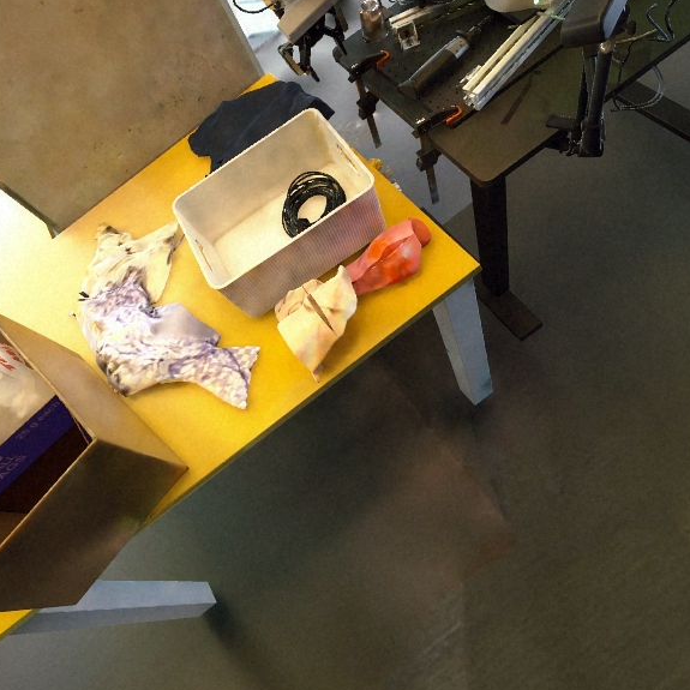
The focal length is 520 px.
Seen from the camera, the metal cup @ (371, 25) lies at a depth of 4.0 feet.
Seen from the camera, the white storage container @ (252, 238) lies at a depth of 4.0 feet.
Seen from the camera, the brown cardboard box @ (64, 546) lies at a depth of 2.9 feet.
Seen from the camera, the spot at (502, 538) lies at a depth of 5.1 feet.
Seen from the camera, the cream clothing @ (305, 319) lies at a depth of 3.2 feet.
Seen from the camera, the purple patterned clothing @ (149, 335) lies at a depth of 3.8 feet.
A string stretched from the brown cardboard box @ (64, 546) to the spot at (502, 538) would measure 3.9 feet.
